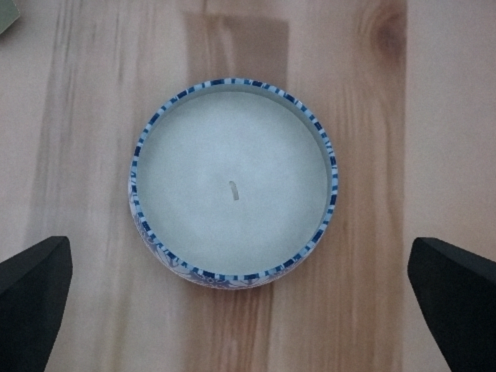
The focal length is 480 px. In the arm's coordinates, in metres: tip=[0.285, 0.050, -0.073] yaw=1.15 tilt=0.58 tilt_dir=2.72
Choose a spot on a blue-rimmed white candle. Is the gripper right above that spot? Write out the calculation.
Blue-rimmed white candle: pixel (243, 179)
Where the gripper would land: (230, 263)
Gap right in the picture ≈ 0.005 m
Gap up in the picture ≈ 0.024 m
Picture right, in the arm's axes = (cos(yaw), sin(yaw)) = (cos(1.15), sin(1.15)) = (0.408, 0.913)
Picture up, in the arm's axes = (-sin(yaw), cos(yaw)) = (-0.913, 0.408)
Move = gap right × picture right + gap up × picture up = 0.005 × (0.408, 0.913) + 0.024 × (-0.913, 0.408) = (-0.020, 0.014) m
Goal = tip + move = (0.285, 0.050) + (-0.020, 0.014) = (0.265, 0.064) m
Length of the move = √((-0.020)² + 0.014²) = 0.024 m
Lined up (within 0.02 m)? 0.024 ≥ 0.02, so no
